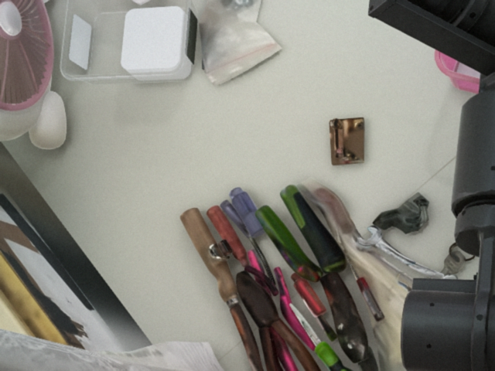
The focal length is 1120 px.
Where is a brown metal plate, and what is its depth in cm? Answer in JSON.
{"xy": [347, 148], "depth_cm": 126.6}
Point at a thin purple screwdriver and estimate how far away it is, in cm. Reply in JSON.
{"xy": [237, 222], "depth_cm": 128.1}
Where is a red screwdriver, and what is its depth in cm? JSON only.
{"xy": [233, 240], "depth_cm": 126.7}
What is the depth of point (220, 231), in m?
1.275
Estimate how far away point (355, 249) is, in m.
1.235
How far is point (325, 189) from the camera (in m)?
1.256
